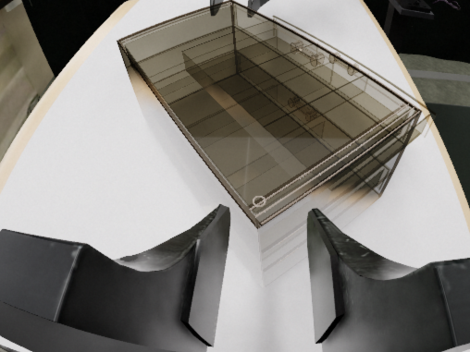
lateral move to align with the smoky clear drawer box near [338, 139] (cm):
right 3.8
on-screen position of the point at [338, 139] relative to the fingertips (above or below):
above
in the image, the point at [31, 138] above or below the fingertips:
above
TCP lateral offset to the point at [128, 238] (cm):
left 12.1
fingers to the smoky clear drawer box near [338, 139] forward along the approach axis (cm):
3.9
